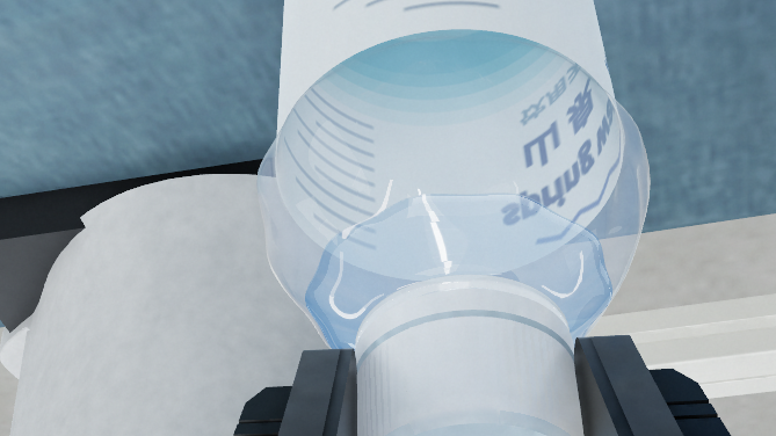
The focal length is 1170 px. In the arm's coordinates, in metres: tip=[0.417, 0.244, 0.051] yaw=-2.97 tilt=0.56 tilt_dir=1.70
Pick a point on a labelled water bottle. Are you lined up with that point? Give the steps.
Labelled water bottle: at (544, 174)
Going straight down, the gripper lands at: (464, 281)
Offset right in the image: about 0.011 m
Offset up in the image: about 0.018 m
Image right, in the arm's axes = (cos(yaw), sin(yaw)) = (cos(-2.97), sin(-2.97)) = (-0.985, -0.171)
Image up, in the arm's axes = (-sin(yaw), cos(yaw)) = (0.171, -0.985)
Move = offset right * image right + offset up * image up = 0.011 * (-0.985, -0.171) + 0.018 * (0.171, -0.985) = (-0.008, -0.020) m
Goal = tip + move = (0.417, 0.244) + (-0.008, -0.020) = (0.409, 0.224) m
Length of the move = sqrt((-0.008)^2 + (-0.020)^2) = 0.022 m
Lined up (within 0.02 m)? 0.022 >= 0.02, so no
